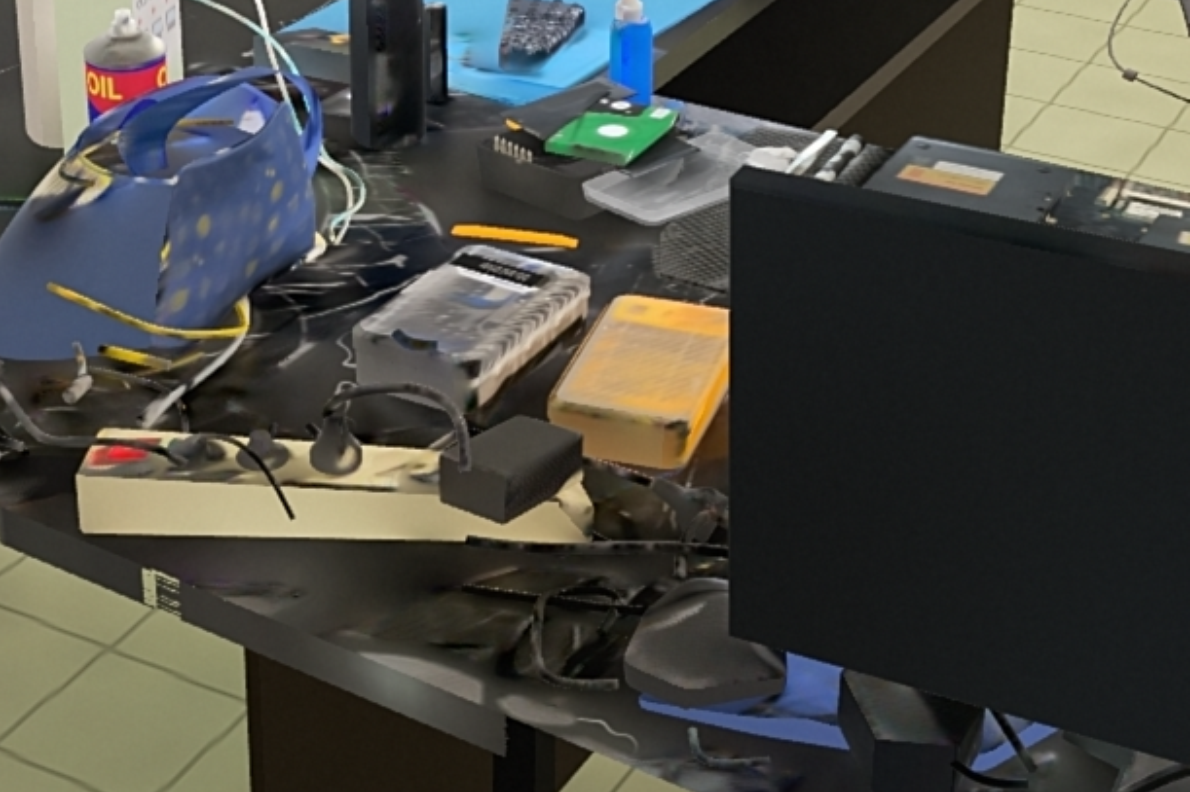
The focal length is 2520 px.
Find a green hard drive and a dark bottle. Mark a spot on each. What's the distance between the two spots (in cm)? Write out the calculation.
Green hard drive: at (600, 135), depth ≈ 203.7 cm
Dark bottle: at (374, 76), depth ≈ 212.3 cm
Difference across the image ≈ 19.1 cm
Depth difference = 212.3 - 203.7 = 8.6 cm
Total distance = √(difference across the image² + depth difference²) = √(19.1² + 8.6²) = 20.9 cm
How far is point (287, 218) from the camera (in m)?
1.917
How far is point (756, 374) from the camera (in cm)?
129.3
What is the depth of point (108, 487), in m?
1.602
